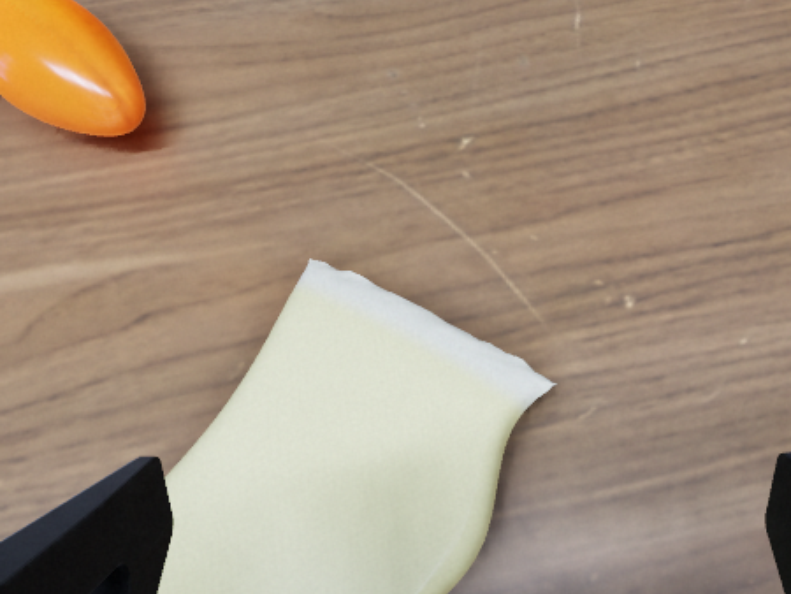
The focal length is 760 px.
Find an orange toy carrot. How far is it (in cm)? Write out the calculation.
Pixel: (79, 79)
Edges: (21, 110), (89, 12)
Size in the image = √((89 − 21)² + (110 − 12)²) = 119 px
True size ≈ 3.7 cm
Distance = focal length × true size / size in the image = 760 × 3.7 / 119 = 23.6 cm
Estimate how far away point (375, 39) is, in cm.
27.1
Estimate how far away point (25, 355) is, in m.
0.217
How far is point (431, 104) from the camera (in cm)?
25.7
